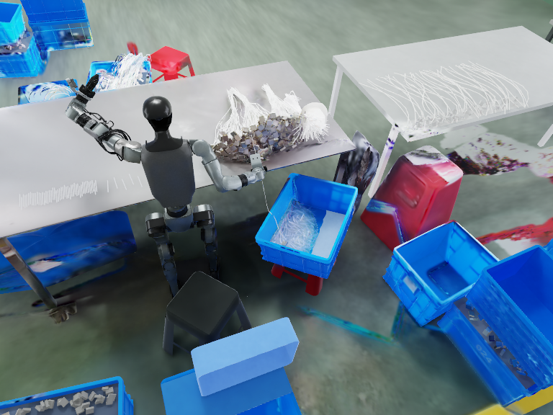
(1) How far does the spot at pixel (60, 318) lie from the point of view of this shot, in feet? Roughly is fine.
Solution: 7 feet.
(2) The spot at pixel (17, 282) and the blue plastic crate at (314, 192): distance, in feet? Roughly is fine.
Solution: 6 feet.
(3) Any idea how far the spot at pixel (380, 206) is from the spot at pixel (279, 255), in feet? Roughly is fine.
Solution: 3 feet.
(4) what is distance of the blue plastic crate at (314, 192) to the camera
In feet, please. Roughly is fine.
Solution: 8 feet.
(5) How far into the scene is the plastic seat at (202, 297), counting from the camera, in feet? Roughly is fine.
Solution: 6 feet.
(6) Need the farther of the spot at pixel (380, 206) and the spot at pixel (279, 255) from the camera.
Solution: The spot at pixel (380, 206).
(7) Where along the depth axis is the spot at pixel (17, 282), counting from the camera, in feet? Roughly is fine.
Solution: 7 feet.
